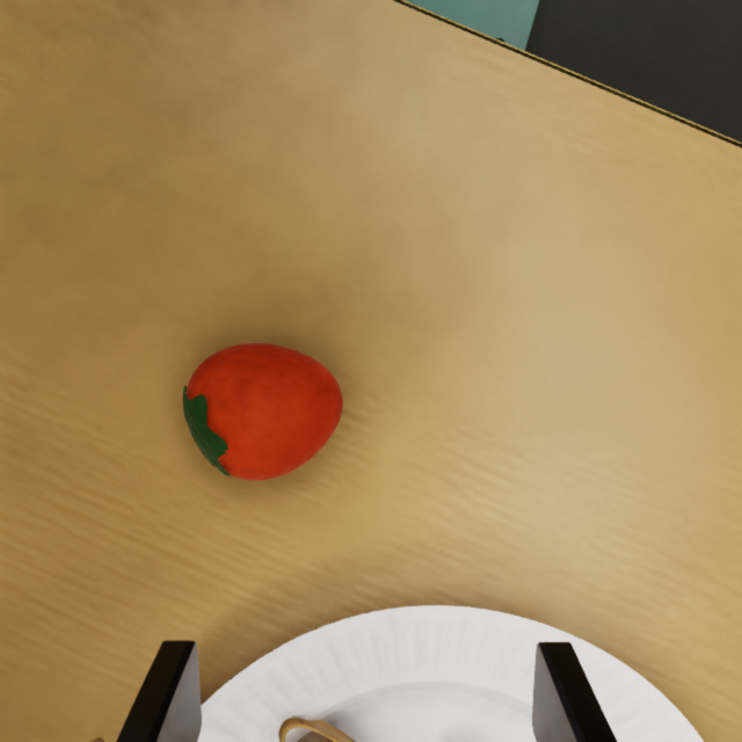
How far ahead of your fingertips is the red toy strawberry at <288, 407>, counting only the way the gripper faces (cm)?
approximately 6.6 centimeters
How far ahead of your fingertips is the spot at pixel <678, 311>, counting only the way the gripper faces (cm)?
approximately 12.2 centimeters
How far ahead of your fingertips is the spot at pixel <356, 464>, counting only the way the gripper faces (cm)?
approximately 10.5 centimeters
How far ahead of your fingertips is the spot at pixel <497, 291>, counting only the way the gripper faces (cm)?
approximately 12.1 centimeters
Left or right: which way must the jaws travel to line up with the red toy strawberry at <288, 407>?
left
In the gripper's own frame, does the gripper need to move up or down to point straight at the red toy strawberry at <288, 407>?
up
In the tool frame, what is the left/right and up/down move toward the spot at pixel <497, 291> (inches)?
1.8 inches to the right, 2.6 inches up
